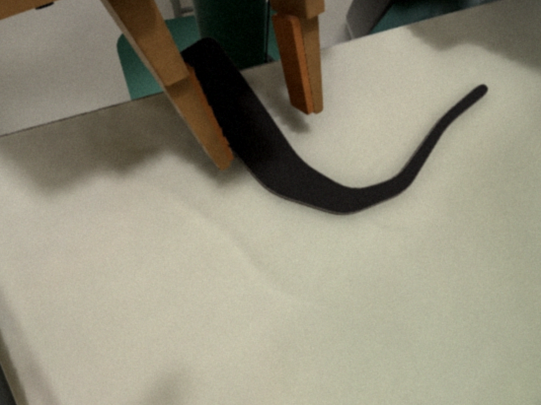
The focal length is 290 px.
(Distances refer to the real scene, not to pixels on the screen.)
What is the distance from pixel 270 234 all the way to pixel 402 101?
3.64 inches

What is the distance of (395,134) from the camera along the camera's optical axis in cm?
13.1

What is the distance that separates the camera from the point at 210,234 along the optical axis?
4.50 inches

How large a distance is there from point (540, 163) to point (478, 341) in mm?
94

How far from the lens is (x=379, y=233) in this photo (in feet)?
0.39

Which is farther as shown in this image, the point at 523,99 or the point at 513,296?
the point at 523,99

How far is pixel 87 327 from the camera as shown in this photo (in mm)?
104

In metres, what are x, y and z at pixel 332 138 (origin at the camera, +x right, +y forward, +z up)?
(0.029, 0.128, 0.030)

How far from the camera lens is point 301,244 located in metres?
0.12

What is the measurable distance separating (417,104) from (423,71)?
22 millimetres

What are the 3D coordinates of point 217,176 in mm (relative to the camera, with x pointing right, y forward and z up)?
(-21, 121, 11)

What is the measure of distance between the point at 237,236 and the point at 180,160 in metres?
0.04

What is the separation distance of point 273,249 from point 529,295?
110 millimetres

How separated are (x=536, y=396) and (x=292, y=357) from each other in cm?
9.5

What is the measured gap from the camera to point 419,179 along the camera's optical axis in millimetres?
125

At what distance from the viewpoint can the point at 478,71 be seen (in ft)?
0.47

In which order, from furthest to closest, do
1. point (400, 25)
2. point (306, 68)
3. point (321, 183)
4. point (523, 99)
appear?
point (400, 25) → point (523, 99) → point (321, 183) → point (306, 68)

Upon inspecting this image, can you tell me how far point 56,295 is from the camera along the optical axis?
0.11m

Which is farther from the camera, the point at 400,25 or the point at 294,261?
the point at 400,25

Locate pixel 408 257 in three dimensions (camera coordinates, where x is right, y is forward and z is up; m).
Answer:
(0.057, 0.115, -0.023)

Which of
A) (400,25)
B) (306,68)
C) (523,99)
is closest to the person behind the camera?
(306,68)

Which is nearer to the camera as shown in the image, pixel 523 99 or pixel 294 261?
pixel 294 261

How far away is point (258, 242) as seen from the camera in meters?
0.11
